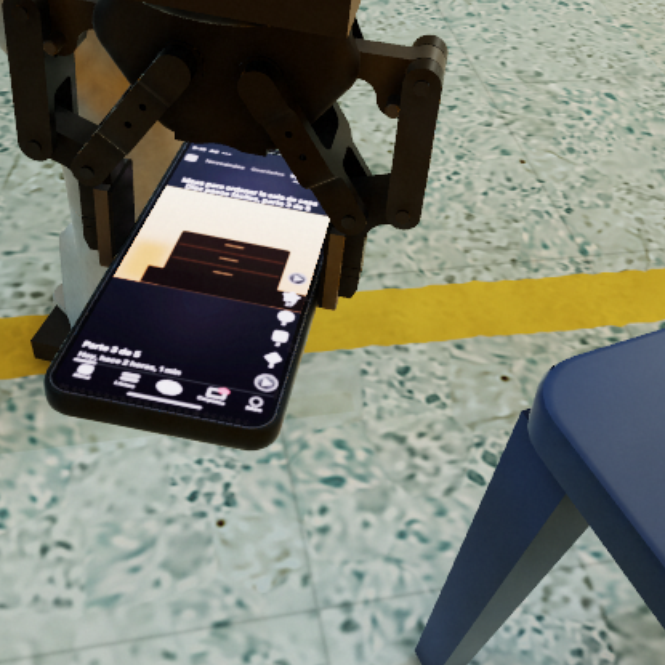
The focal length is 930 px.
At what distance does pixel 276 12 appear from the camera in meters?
0.205

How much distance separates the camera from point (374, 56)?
28.6 cm

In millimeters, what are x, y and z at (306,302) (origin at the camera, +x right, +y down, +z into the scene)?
(-9, -11, 339)

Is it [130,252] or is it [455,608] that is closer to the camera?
[130,252]

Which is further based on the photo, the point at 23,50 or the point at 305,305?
the point at 305,305

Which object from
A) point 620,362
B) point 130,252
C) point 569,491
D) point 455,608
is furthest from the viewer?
point 455,608

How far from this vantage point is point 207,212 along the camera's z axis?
0.374 metres

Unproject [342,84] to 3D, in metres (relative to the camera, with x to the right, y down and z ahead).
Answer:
(0.003, -0.077, 0.288)

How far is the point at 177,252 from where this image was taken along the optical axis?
1.155ft

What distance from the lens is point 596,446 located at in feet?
1.281

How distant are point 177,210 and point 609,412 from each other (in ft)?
0.668

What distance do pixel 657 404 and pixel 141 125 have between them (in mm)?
252

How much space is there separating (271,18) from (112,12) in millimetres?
98

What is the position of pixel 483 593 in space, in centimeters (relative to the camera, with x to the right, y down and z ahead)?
(8.3, 14.3, 50.9)

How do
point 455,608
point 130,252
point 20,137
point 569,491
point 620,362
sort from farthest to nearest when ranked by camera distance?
point 455,608 → point 620,362 → point 569,491 → point 130,252 → point 20,137

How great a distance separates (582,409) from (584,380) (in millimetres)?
18

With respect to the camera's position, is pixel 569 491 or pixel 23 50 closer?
pixel 23 50

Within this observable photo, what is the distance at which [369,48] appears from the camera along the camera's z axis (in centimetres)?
28.8

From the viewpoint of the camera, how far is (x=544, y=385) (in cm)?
41.5

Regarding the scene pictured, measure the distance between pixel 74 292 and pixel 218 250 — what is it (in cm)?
43.0

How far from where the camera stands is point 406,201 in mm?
310

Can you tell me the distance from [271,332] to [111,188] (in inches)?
3.02

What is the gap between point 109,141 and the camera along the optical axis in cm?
31.1
